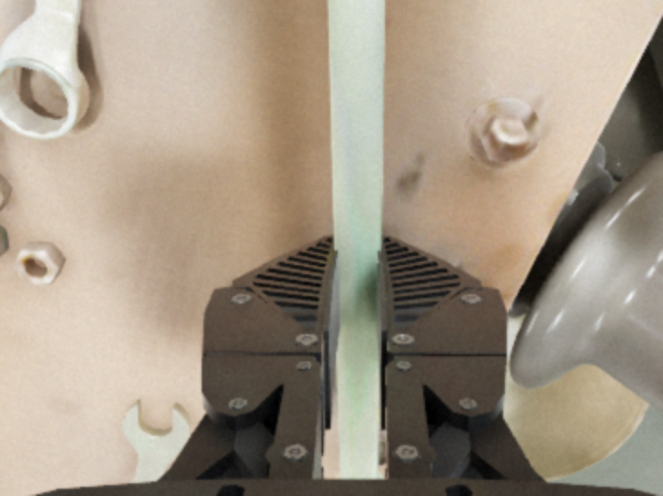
1. Give your best guess for how wide the flange bolt at (x=507, y=133) is. [millimetres] Don't use digits.
Fourteen millimetres
2. Looking at this photo, what's the depth of the flange bolt at (x=507, y=133) (millimetres)? Don't use digits.
Two hundred eleven millimetres
